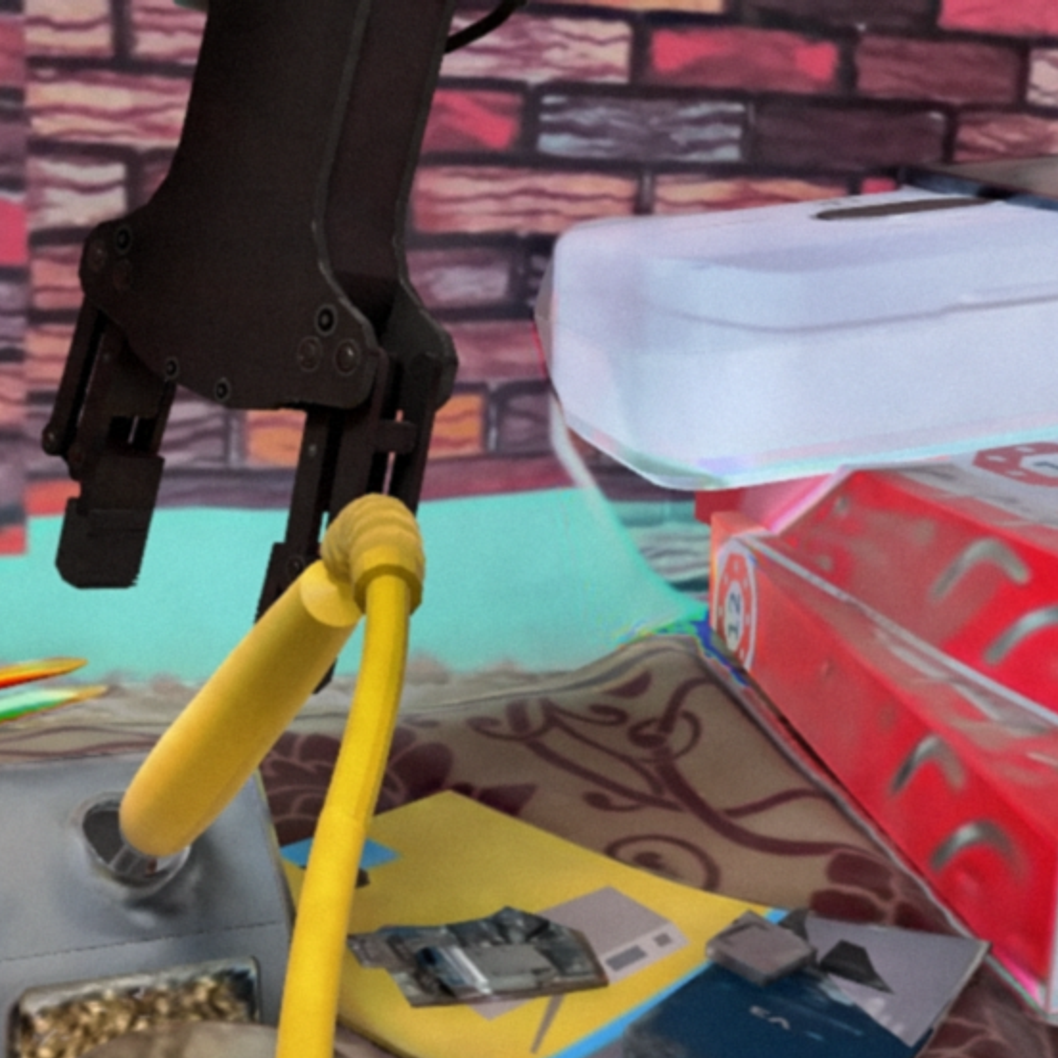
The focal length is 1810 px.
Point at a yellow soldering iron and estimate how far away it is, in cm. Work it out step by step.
Pixel: (198, 792)
Endpoints: (195, 696), (266, 754)
Size in the image = sqrt((266 - 195)**2 + (754 - 696)**2) = 92 px
Actual size ~ 1.4 cm
Distance from the camera = focal length * actual size / size in the image = 1810 * 1.4 / 92 = 27.5 cm
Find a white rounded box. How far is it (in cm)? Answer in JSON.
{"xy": [892, 380], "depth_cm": 60.4}
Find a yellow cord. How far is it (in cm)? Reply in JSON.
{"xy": [390, 587], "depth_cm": 19.6}
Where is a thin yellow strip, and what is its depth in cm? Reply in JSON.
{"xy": [10, 675], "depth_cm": 61.8}
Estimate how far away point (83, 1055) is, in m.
0.347
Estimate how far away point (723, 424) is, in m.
0.595
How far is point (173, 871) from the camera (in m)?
0.369
